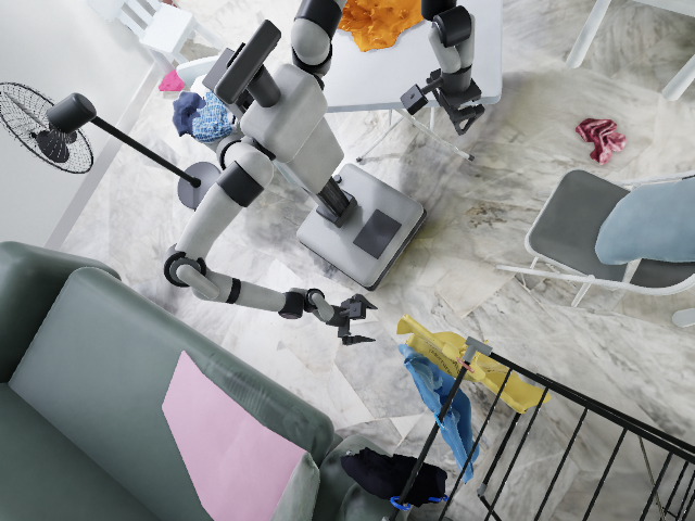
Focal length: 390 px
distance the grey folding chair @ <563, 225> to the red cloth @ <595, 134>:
74 cm.
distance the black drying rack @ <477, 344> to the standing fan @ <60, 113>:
174 cm.
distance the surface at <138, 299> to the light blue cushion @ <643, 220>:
202 cm.
